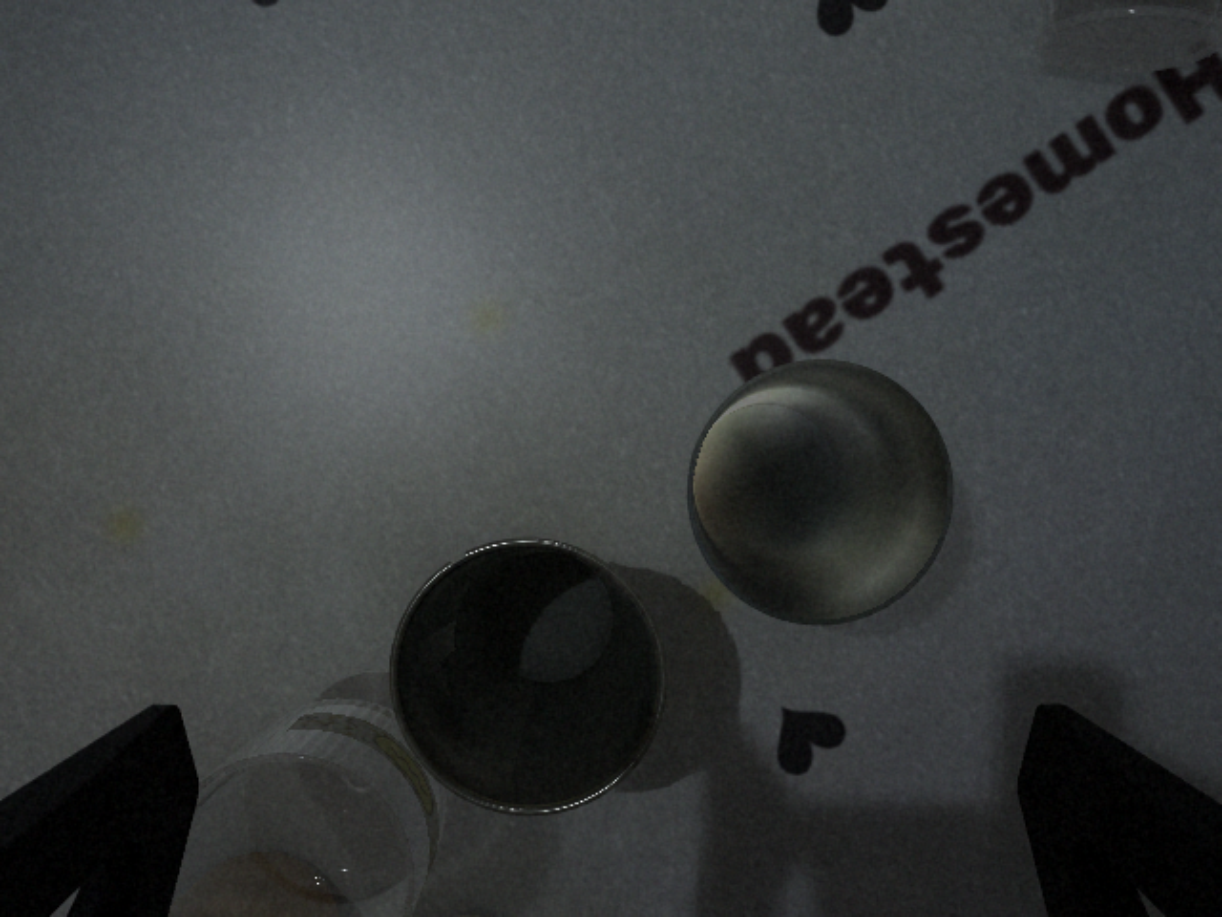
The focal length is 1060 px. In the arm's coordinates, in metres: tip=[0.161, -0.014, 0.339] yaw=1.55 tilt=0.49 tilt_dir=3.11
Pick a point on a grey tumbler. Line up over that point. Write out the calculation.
Grey tumbler: at (787, 490)
Going straight down, the gripper lands at: (607, 525)
Gap right in the image ≈ 0.069 m
Gap up in the image ≈ 0.013 m
Image right, in the arm's axes = (cos(yaw), sin(yaw)) = (cos(1.55), sin(1.55)) = (0.021, 1.000)
Image up, in the arm's axes = (-sin(yaw), cos(yaw)) = (-1.000, 0.021)
Move = gap right * image right + gap up * image up = 0.069 * (0.021, 1.000) + 0.013 * (-1.000, 0.021) = (-0.012, 0.069) m
Target = tip + move = (0.161, -0.014) + (-0.012, 0.069) = (0.149, 0.055) m
Distance to move = sqrt((-0.012)^2 + 0.069^2) = 0.070 m
Lined up to begin with (within 0.02 m)? 0.070 >= 0.02, so no
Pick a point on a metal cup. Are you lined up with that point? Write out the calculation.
Metal cup: at (547, 725)
Going straight down, the gripper lands at: (607, 525)
Gap right in the image ≈ -0.021 m
Gap up in the image ≈ -0.064 m
Image right, in the arm's axes = (cos(yaw), sin(yaw)) = (cos(1.55), sin(1.55)) = (0.021, 1.000)
Image up, in the arm's axes = (-sin(yaw), cos(yaw)) = (-1.000, 0.021)
Move = gap right * image right + gap up * image up = -0.021 * (0.021, 1.000) + (-0.064) * (-1.000, 0.021) = (0.064, -0.022) m
Target = tip + move = (0.161, -0.014) + (0.064, -0.022) = (0.225, -0.036) m
Distance to move = sqrt(0.064^2 + (-0.022)^2) = 0.068 m
Lined up (within 0.02 m)? 0.068 >= 0.02, so no
